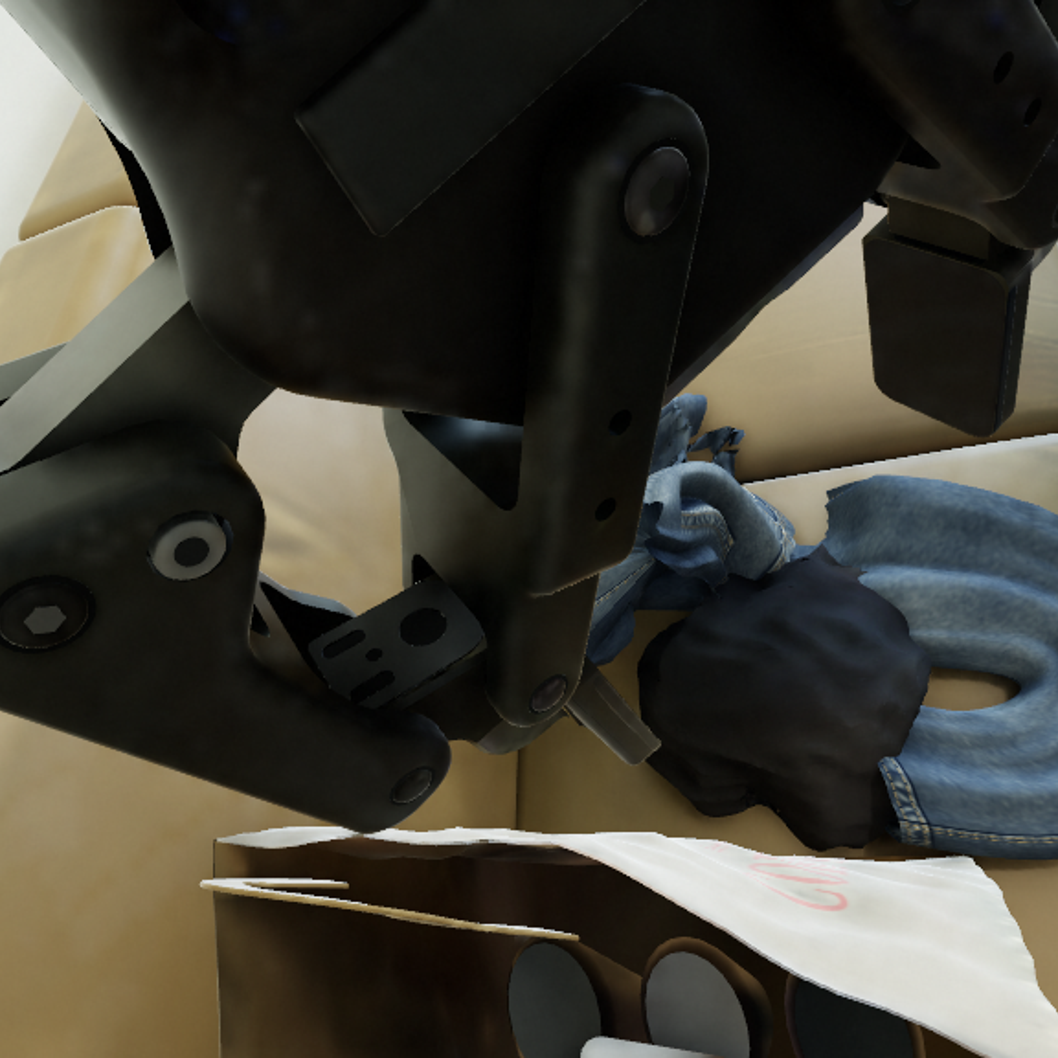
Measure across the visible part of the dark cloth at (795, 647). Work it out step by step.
Real size: about 20.4 cm
Edge pixels: (743, 811), (827, 551)
Size in the image = sqrt((827 - 743)^2 + (811 - 551)^2) = 273 px
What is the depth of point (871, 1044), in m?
0.283
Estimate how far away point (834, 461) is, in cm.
68.9
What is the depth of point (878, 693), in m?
0.490
